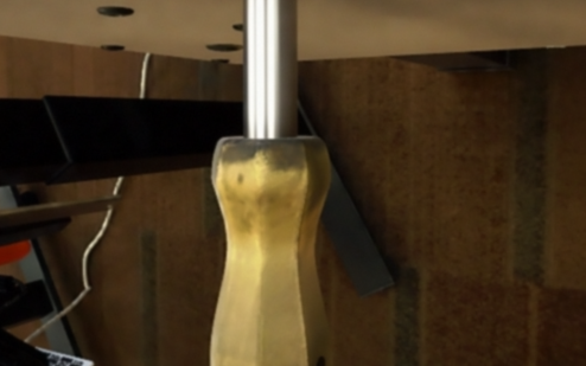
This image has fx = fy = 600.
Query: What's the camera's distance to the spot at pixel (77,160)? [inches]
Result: 23.4
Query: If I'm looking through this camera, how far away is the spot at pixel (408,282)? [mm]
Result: 1021
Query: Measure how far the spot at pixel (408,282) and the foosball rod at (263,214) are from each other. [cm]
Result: 89.4
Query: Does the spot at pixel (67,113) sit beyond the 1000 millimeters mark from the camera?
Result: No.
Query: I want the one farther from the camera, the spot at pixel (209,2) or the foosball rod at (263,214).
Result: spot at pixel (209,2)
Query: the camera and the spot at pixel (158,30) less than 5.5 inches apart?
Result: No.
